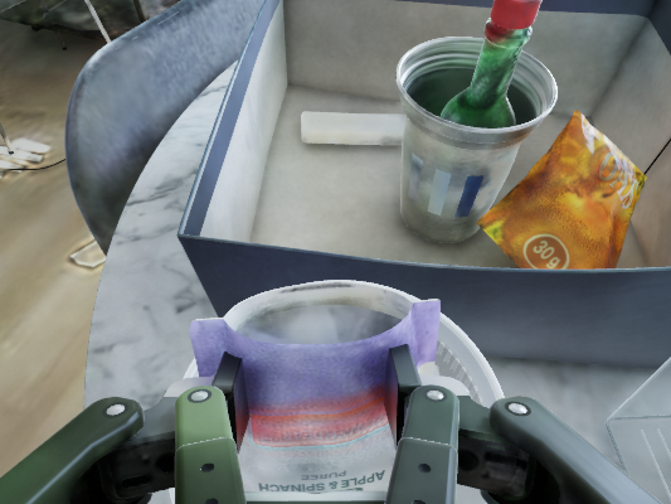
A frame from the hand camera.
In this picture, how far from the camera is the orange packet at column 559, row 197, in inches? Format: JSON
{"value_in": 12.0}
When you look at this photo, can you tell me which of the two, the spot at pixel column 127, row 297 or the small off-white block at column 384, row 124, is positioned farther away from the camera that took it? Format: JSON
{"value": "small off-white block at column 384, row 124"}
Which is the more distant of the spot at pixel column 231, row 339 and the spot at pixel column 301, row 478? Format: JSON
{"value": "spot at pixel column 301, row 478"}
Please tell me the depth of the spot at pixel column 118, row 308 as seen from the camera. In inches, please. Format: JSON
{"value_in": 14.2}
How far away from the viewer does the spot at pixel column 336, row 164 sit, in inches? Format: JSON
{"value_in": 17.3}
How far are the small off-white block at column 384, row 124 and the orange packet at column 559, row 197 from each other, in inches? Format: JSON
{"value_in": 7.3}
